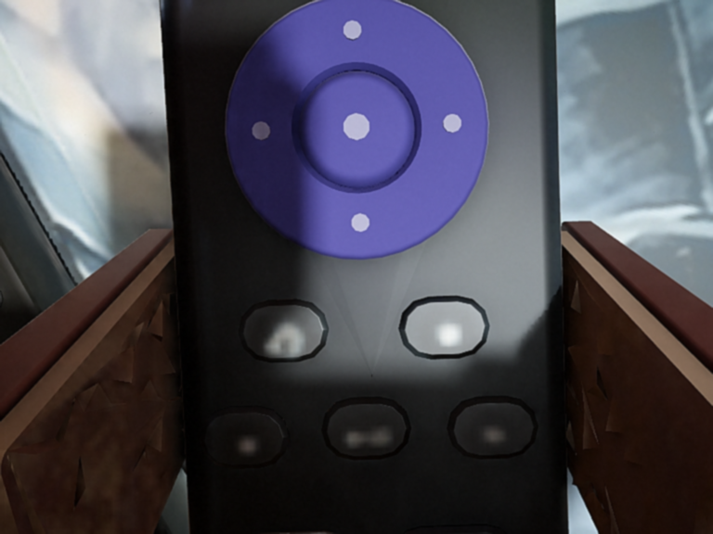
What depth does the camera see the spot at pixel (x=679, y=48) at?
A) 0.358 m
B) 0.113 m
C) 0.063 m
D) 0.201 m
B)
How far is the spot at pixel (x=654, y=157) from where the picture was taken?
A) 0.114 m
B) 0.066 m
A)
Say how far the spot at pixel (x=40, y=291) is from the spot at pixel (x=654, y=157).
A) 0.247 m
B) 0.121 m
B)
The spot at pixel (x=693, y=172) is how far from the camera?
A) 0.215 m
B) 0.114 m
B)
the depth at the spot at pixel (x=40, y=291)?
A) 0.101 m
B) 0.169 m
A)
Check whether the spot at pixel (x=88, y=362) lies at a greater depth than the spot at pixel (x=688, y=234).
A) No
B) Yes
A)
